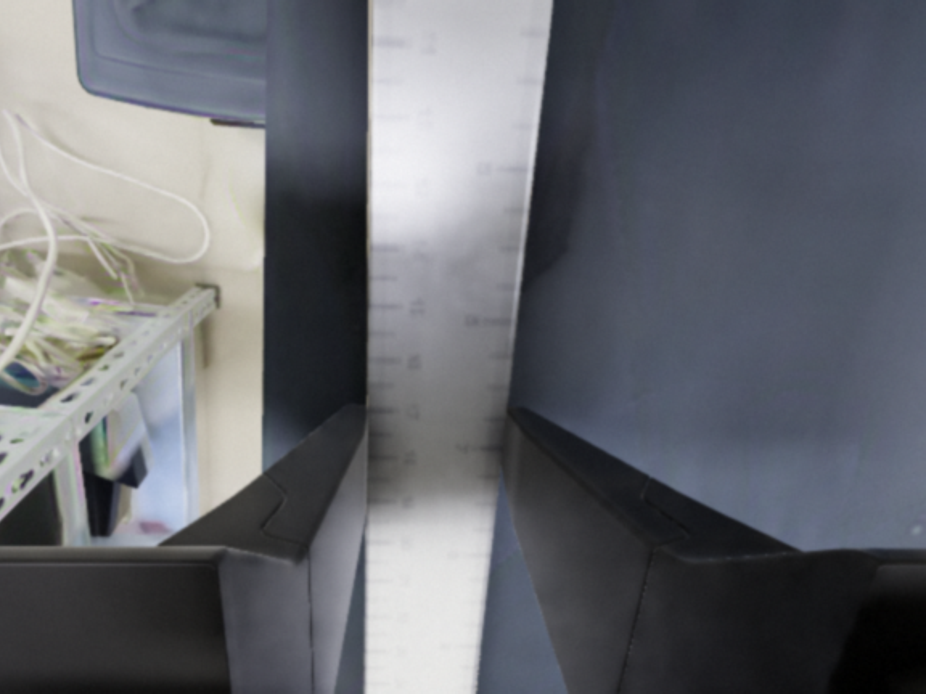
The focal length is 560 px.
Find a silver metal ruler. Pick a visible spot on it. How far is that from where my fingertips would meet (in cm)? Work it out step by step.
Where the fingertips would meet: at (427, 432), depth ~ 11.0 cm
Silver metal ruler: at (473, 55), depth ~ 8.3 cm
Forward = object depth - fingertip depth = 8.3 - 11.0 = -2.7 cm
Right of the fingertips ~ 0.6 cm
Down from the fingertips ~ -5.9 cm
Distance = sqrt(forward**2 + right**2 + down**2) = sqrt((-2.7)**2 + 0.6**2 + (-5.9)**2) = 6.5 cm
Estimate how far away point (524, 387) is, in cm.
13.1
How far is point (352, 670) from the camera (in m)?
0.160
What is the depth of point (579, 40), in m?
0.106
